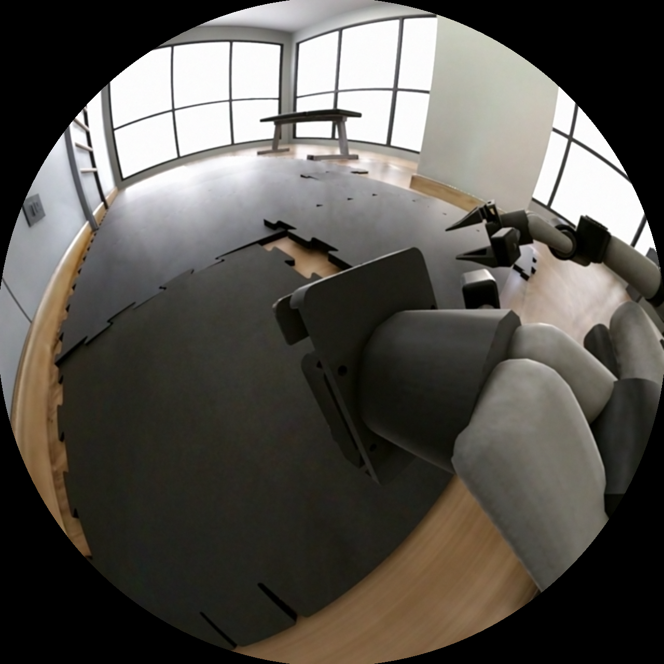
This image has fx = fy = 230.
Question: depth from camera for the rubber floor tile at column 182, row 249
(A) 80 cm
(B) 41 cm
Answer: (B) 41 cm

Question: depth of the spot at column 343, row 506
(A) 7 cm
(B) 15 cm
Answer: (B) 15 cm

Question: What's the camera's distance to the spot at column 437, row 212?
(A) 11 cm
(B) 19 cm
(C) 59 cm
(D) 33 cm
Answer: (C) 59 cm

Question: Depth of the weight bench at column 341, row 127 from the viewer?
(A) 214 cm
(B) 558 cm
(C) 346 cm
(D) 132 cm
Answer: (D) 132 cm

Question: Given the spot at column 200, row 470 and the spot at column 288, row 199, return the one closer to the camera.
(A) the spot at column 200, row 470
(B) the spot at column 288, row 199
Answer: (A) the spot at column 200, row 470

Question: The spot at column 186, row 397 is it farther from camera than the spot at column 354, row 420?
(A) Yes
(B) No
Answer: (A) Yes

